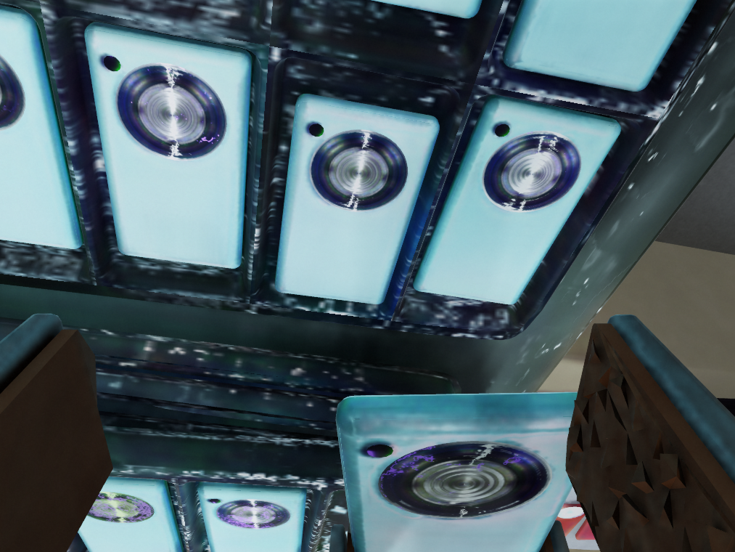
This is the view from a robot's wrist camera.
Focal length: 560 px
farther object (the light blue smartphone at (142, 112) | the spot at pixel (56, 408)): the light blue smartphone at (142, 112)
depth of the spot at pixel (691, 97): 22 cm
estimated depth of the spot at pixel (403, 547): 16 cm
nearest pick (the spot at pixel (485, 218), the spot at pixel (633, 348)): the spot at pixel (633, 348)
